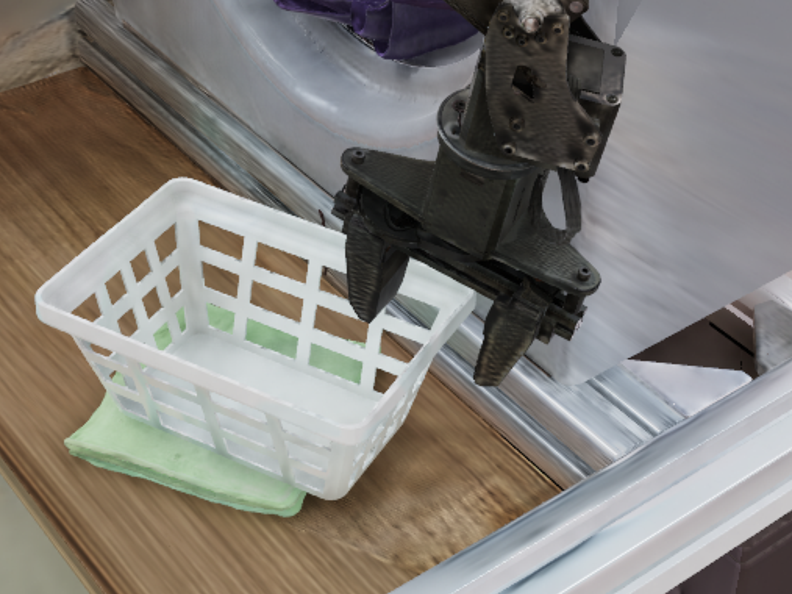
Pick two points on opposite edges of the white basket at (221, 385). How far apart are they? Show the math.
True span ~ 10.2 cm
Edges: (195, 443), (291, 215)
Span in the image = sqrt((291 - 195)**2 + (443 - 215)**2) = 247 px
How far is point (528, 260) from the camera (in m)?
0.56
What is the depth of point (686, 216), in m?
0.65
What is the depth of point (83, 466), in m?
0.67
